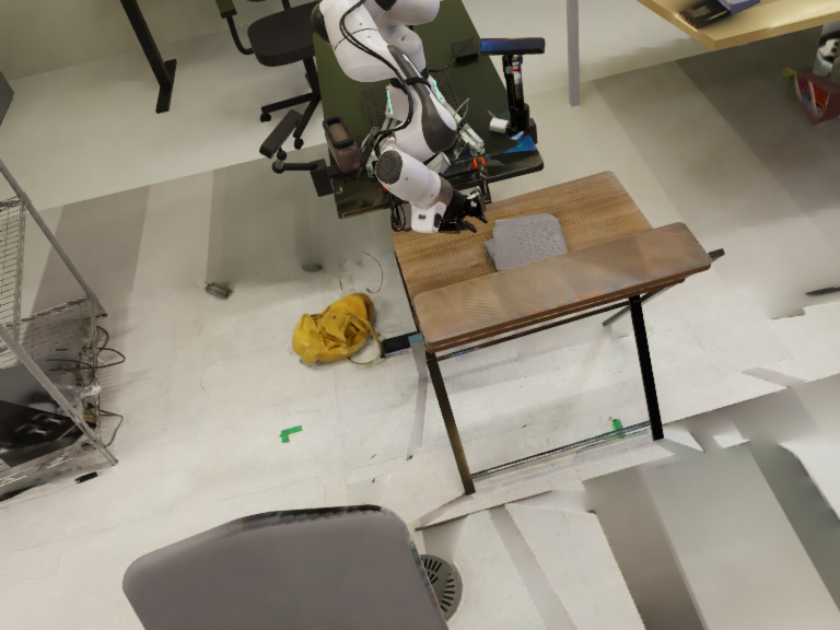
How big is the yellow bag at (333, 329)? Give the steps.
True span ≈ 28.2 cm
Edges: (294, 329), (373, 329)
Span in pixels = 373 - 294 = 79 px
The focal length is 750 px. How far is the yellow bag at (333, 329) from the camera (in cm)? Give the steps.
Distance from the camera = focal length × true span / span in pixels = 750 × 28.2 / 79 = 267.7 cm
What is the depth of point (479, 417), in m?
2.409
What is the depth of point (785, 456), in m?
2.136
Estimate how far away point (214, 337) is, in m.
2.872
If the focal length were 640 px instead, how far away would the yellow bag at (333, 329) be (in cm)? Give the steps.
Distance from the camera = focal length × true span / span in pixels = 640 × 28.2 / 79 = 228.5 cm
